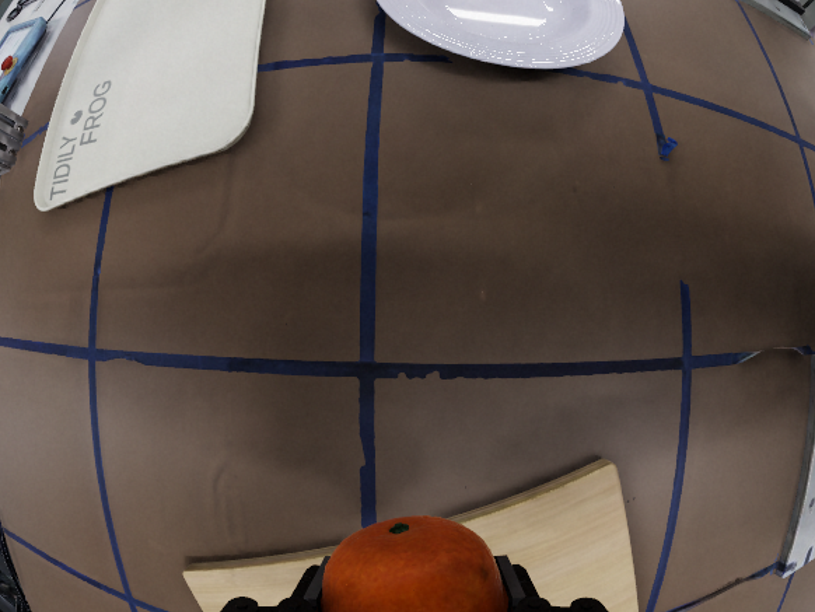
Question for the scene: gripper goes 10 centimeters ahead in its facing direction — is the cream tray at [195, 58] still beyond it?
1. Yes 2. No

2

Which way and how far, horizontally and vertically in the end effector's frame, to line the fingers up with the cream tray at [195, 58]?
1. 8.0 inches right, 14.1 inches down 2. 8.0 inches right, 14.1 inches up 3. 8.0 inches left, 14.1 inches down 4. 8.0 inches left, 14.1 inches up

4

